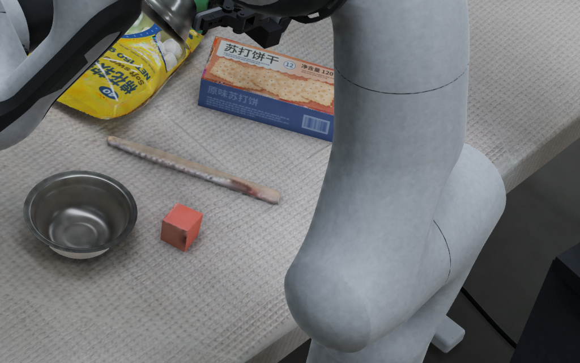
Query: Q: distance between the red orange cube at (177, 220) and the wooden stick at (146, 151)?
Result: 0.15 meters
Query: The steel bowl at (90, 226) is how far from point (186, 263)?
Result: 0.13 meters
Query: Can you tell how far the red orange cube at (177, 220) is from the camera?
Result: 1.62 meters
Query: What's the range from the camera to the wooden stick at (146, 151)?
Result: 1.72 meters
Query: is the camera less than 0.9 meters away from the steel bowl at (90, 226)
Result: No
